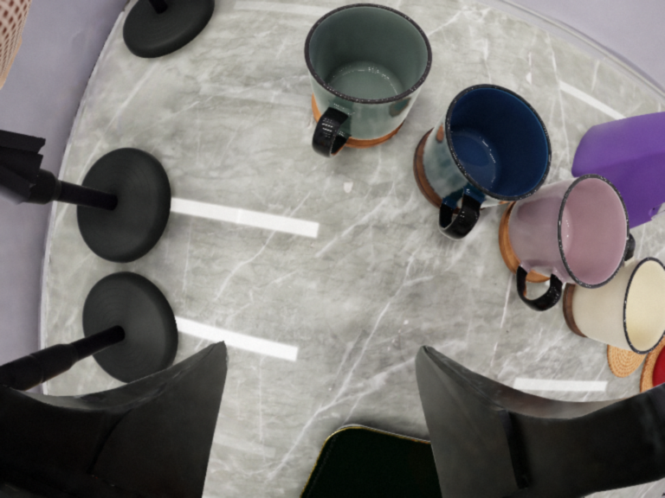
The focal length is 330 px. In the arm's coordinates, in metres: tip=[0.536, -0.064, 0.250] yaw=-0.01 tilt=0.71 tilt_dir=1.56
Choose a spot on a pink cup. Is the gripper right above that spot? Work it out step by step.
Pink cup: at (578, 246)
Going straight down, the gripper lands at: (322, 292)
Gap right in the image ≈ 0.251 m
Gap up in the image ≈ 0.039 m
Image right, in the arm's axes = (cos(yaw), sin(yaw)) = (cos(-0.01), sin(-0.01)) = (1.000, -0.010)
Image up, in the arm's axes = (-sin(yaw), cos(yaw)) = (0.010, 1.000)
Move = gap right × image right + gap up × image up = 0.251 × (1.000, -0.010) + 0.039 × (0.010, 1.000) = (0.251, 0.036) m
Target = tip + move = (0.536, -0.064) + (0.251, 0.036) = (0.787, -0.028) m
Length of the move = √(0.251² + 0.036²) = 0.254 m
Lined up (within 0.02 m)? 0.254 ≥ 0.02, so no
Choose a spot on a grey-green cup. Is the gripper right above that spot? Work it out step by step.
Grey-green cup: at (378, 74)
Going straight down, the gripper lands at: (322, 292)
Gap right in the image ≈ 0.054 m
Gap up in the image ≈ 0.202 m
Image right, in the arm's axes = (cos(yaw), sin(yaw)) = (cos(-0.01), sin(-0.01)) = (1.000, -0.010)
Image up, in the arm's axes = (-sin(yaw), cos(yaw)) = (0.010, 1.000)
Move = gap right × image right + gap up × image up = 0.054 × (1.000, -0.010) + 0.202 × (0.010, 1.000) = (0.056, 0.201) m
Target = tip + move = (0.536, -0.064) + (0.056, 0.201) = (0.592, 0.137) m
Length of the move = √(0.056² + 0.201²) = 0.209 m
Lined up (within 0.02 m)? 0.209 ≥ 0.02, so no
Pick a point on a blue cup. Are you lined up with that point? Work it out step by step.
Blue cup: at (500, 129)
Going straight down, the gripper lands at: (322, 292)
Gap right in the image ≈ 0.157 m
Gap up in the image ≈ 0.142 m
Image right, in the arm's axes = (cos(yaw), sin(yaw)) = (cos(-0.01), sin(-0.01)) = (1.000, -0.010)
Image up, in the arm's axes = (-sin(yaw), cos(yaw)) = (0.010, 1.000)
Move = gap right × image right + gap up × image up = 0.157 × (1.000, -0.010) + 0.142 × (0.010, 1.000) = (0.158, 0.140) m
Target = tip + move = (0.536, -0.064) + (0.158, 0.140) = (0.694, 0.076) m
Length of the move = √(0.158² + 0.140²) = 0.211 m
Lined up (within 0.02 m)? 0.211 ≥ 0.02, so no
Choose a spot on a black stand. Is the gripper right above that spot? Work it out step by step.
Black stand: at (145, 341)
Going straight down, the gripper lands at: (322, 292)
Gap right in the image ≈ -0.171 m
Gap up in the image ≈ -0.049 m
Image right, in the arm's axes = (cos(yaw), sin(yaw)) = (cos(-0.01), sin(-0.01)) = (1.000, -0.010)
Image up, in the arm's axes = (-sin(yaw), cos(yaw)) = (0.010, 1.000)
Move = gap right × image right + gap up × image up = -0.171 × (1.000, -0.010) + (-0.049) × (0.010, 1.000) = (-0.171, -0.047) m
Target = tip + move = (0.536, -0.064) + (-0.171, -0.047) = (0.365, -0.111) m
Length of the move = √((-0.171)² + (-0.047)²) = 0.177 m
Lined up (within 0.02 m)? 0.177 ≥ 0.02, so no
